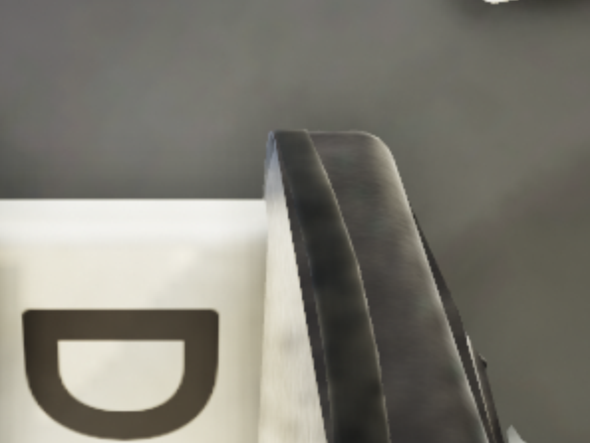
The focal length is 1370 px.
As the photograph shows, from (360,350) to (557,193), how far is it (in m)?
0.061

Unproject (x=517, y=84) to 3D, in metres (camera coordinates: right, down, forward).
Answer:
(0.017, -0.010, 0.106)

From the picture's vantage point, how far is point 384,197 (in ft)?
0.215

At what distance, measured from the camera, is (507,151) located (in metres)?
0.108

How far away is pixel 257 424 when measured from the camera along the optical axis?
0.260 ft

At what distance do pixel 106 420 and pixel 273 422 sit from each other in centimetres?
1.4

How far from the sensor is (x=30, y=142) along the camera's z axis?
0.104 m

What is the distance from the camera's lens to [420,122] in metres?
0.106

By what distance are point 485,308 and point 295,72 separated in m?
0.026

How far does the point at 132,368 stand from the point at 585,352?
0.171 ft

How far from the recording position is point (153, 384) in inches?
3.05

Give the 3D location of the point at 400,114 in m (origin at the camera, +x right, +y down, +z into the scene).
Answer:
(0.008, -0.008, 0.106)

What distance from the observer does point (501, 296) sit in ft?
0.374

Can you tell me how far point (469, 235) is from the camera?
0.364ft

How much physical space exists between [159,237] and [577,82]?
45mm

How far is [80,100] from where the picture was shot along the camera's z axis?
0.339ft

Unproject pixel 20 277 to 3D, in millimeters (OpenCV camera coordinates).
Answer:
(-15, 3, 74)
